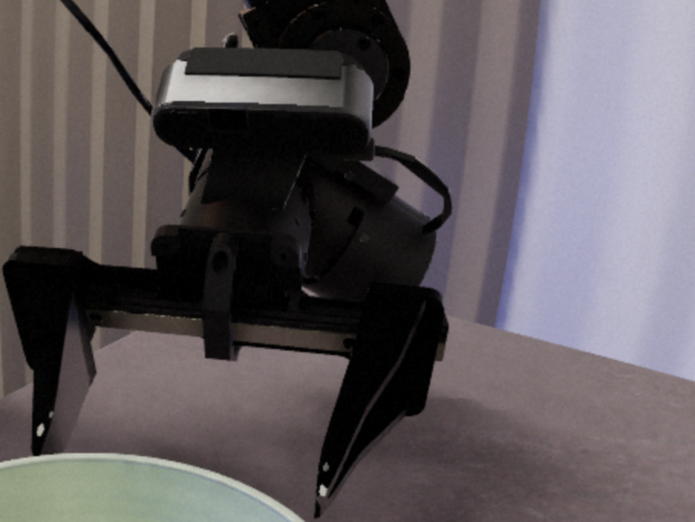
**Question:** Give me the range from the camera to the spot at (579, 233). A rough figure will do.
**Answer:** Roughly 121 cm from the viewpoint.

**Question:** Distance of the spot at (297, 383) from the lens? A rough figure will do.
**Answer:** Its depth is about 44 cm.

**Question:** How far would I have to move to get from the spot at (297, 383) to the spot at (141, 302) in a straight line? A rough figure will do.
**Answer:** Roughly 16 cm in a straight line.

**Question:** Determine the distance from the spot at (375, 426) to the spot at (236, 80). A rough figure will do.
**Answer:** My estimate is 14 cm.

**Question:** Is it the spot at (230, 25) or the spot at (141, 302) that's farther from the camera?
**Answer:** The spot at (230, 25) is the farther one.

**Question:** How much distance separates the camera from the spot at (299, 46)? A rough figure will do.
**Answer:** Depth: 34 cm.

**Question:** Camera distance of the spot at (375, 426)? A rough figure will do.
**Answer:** 29 cm, roughly.

